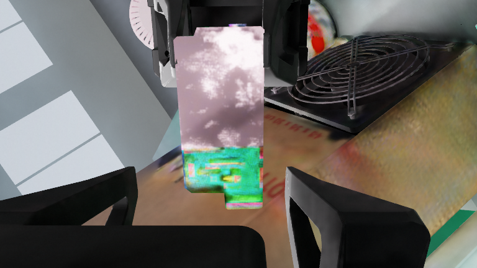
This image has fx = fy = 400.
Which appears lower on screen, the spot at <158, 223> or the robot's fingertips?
The spot at <158, 223>.

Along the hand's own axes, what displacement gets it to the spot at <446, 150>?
Right by 20.1 centimeters; down by 7.9 centimeters; forward by 18.1 centimeters.

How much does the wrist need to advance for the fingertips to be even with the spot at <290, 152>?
15.3 centimeters.

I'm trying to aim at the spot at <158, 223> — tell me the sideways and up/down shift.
Left by 5.5 centimeters; down by 11.8 centimeters.

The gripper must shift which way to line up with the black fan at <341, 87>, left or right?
Right.

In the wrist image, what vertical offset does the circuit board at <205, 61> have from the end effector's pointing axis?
Up by 4.3 centimeters.

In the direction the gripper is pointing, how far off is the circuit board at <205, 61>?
3.0 centimeters.

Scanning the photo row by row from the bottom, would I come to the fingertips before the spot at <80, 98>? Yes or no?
Yes.

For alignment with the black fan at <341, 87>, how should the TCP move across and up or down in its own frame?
Right by 10.5 centimeters; down by 2.6 centimeters.

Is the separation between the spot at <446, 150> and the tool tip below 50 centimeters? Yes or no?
Yes.

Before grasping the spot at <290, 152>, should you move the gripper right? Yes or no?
Yes.

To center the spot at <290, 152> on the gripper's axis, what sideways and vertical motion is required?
Right by 5.5 centimeters; down by 6.7 centimeters.

